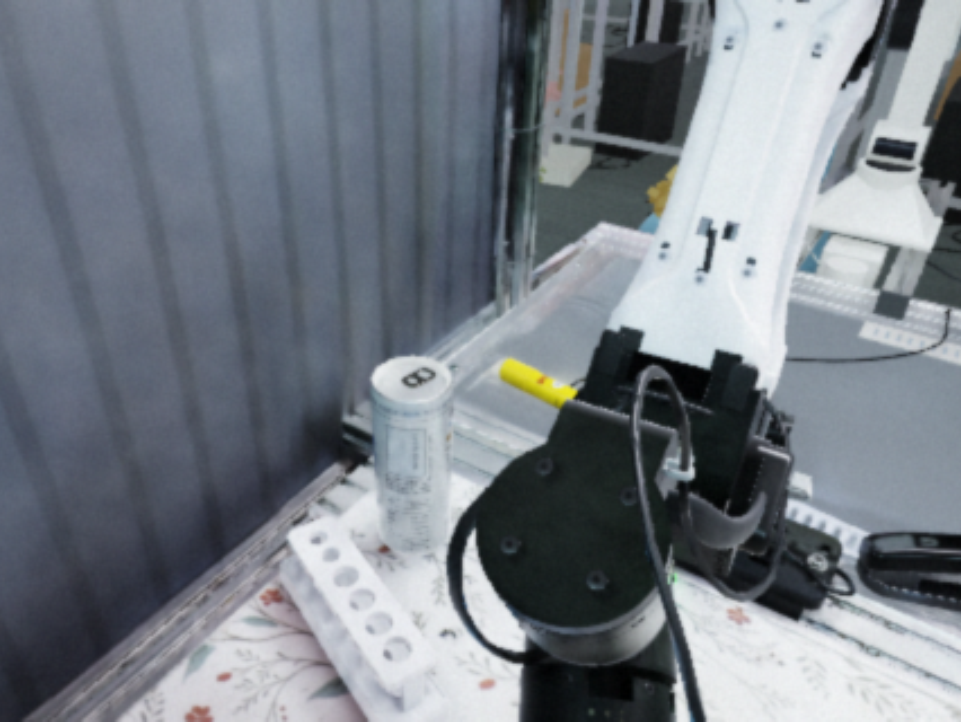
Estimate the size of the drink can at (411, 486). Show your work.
Actual size: about 15.2 cm
Edges: (411, 356), (411, 557)
Size in pixels = 557 - 356 = 201 px
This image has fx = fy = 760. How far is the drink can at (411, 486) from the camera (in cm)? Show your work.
Depth = focal length * actual size / size in pixels = 760 * 15.2 / 201 = 57.5 cm
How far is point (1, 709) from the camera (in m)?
0.507
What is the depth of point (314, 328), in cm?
64.1
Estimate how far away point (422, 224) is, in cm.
72.9
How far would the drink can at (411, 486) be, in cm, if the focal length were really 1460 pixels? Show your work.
Depth = focal length * actual size / size in pixels = 1460 * 15.2 / 201 = 110.4 cm
